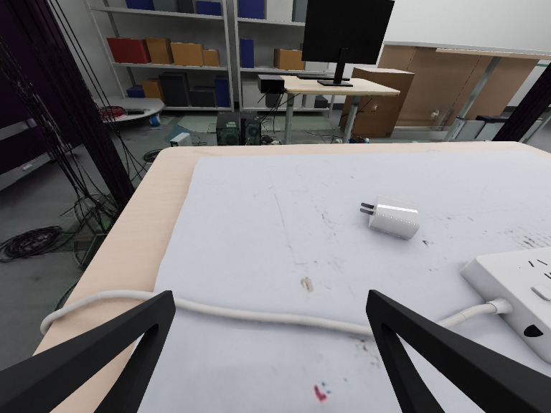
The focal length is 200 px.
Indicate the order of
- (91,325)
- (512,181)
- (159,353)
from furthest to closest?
(512,181)
(91,325)
(159,353)

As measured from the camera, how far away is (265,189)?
0.319 m

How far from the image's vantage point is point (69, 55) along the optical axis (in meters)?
0.714

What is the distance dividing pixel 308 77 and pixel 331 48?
0.287 m

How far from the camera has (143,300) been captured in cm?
19.3

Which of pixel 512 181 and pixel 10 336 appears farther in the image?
pixel 10 336

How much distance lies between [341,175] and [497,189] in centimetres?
27.4

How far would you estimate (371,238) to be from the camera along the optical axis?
0.250 m

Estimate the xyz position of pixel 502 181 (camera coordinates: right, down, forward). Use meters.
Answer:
(0.428, -0.047, 0.378)

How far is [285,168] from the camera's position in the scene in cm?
37.4

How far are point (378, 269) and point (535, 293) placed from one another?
4.84 inches

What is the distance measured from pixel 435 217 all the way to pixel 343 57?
146.5cm

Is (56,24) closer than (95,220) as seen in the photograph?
Yes

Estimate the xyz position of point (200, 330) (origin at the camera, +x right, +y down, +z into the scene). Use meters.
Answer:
(-0.061, 0.101, 0.163)

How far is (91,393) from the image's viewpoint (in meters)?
0.142

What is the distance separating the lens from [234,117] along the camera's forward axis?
1509 millimetres

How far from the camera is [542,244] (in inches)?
10.15
